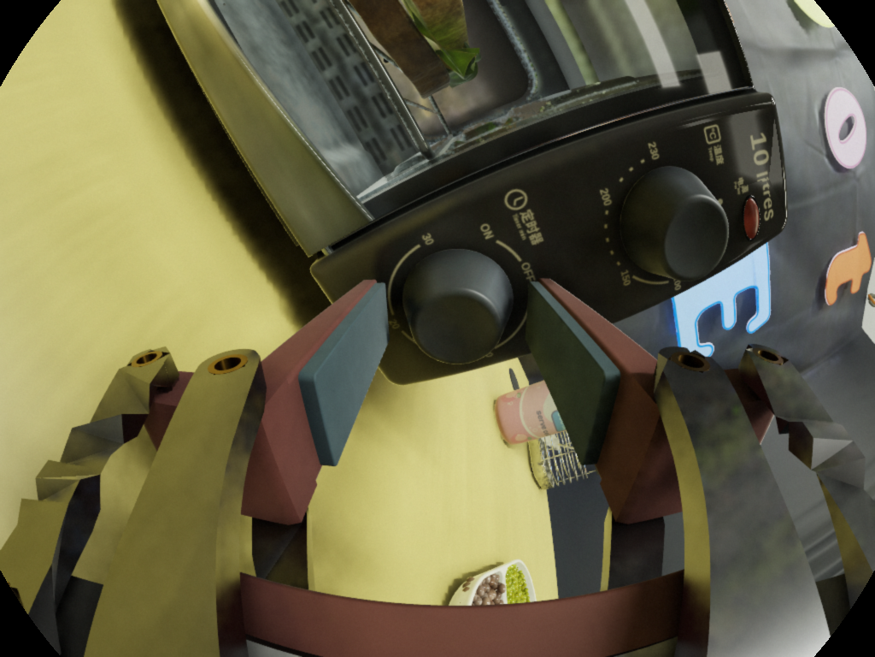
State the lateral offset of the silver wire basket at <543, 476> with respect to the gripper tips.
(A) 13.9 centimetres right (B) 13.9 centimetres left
(A)
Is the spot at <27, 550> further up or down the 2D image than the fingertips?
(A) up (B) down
(B)
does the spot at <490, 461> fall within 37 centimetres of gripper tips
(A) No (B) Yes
(B)
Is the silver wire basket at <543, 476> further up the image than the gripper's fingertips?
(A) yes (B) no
(B)
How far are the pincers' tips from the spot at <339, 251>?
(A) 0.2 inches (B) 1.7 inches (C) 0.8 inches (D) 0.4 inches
(B)
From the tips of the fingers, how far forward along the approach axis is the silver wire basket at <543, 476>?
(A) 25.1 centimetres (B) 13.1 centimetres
(A)
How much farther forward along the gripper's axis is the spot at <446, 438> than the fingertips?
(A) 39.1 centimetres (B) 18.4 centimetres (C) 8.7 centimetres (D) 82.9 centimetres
(C)
